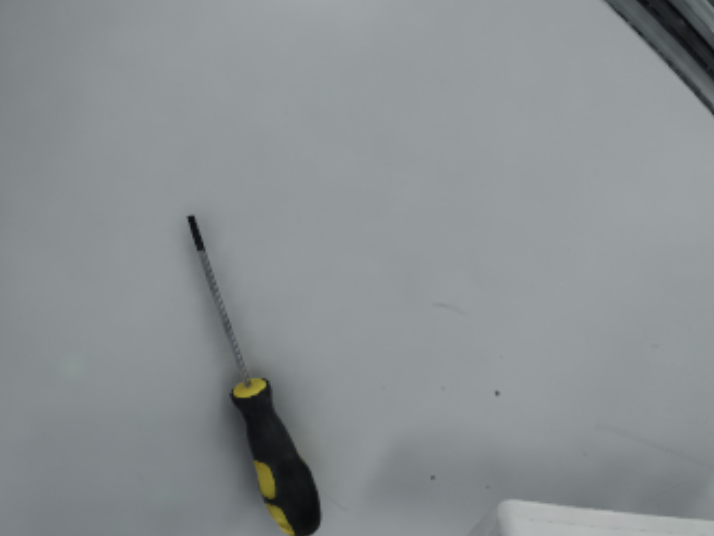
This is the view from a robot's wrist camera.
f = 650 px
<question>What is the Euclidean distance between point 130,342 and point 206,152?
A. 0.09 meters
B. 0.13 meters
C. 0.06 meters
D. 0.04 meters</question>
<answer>A</answer>
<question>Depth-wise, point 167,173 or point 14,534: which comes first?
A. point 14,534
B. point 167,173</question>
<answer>B</answer>
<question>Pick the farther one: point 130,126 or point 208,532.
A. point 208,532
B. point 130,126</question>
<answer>A</answer>
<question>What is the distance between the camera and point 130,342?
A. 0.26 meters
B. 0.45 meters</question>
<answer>A</answer>
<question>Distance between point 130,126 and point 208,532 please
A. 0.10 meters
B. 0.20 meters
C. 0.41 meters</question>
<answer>B</answer>
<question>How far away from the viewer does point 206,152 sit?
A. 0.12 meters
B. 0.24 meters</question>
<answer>B</answer>
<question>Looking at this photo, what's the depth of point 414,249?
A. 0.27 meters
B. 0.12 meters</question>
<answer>A</answer>
